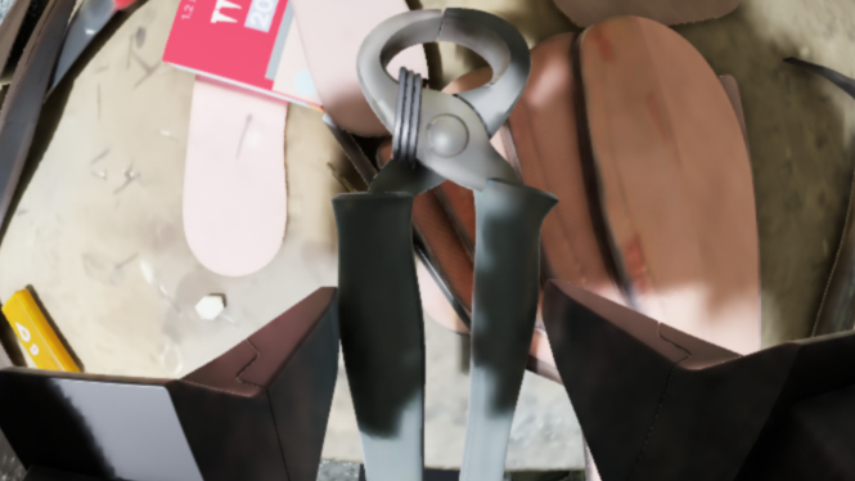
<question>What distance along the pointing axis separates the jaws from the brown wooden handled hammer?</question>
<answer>0.06 m</answer>
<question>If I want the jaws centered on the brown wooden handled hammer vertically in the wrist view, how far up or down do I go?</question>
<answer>down: 0.04 m</answer>
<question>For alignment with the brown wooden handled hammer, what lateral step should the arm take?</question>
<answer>right: 0.26 m</answer>
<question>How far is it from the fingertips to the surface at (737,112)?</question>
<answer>0.19 m</answer>
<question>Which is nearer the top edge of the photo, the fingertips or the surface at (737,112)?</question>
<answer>the surface at (737,112)</answer>
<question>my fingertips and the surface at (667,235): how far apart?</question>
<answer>0.11 m</answer>
